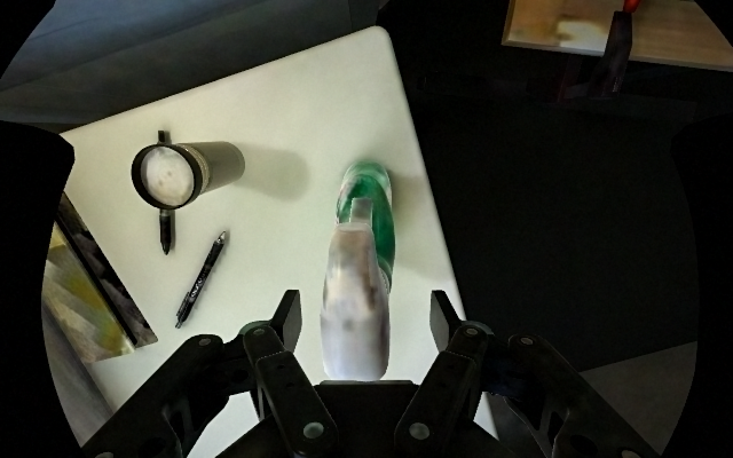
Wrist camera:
Is the pen located at <165, 243> right of the gripper or left of it? Answer: Left
Hey, is point <253, 420> within 200 mm of your fingertips right now? Answer: No
tool tip to the black pen located at <203, 274>, distance please Answer: 298 mm
wrist view, how much up or down to line the jaws with the translucent jar located at <217, 172>? Answer: Up: 52 mm
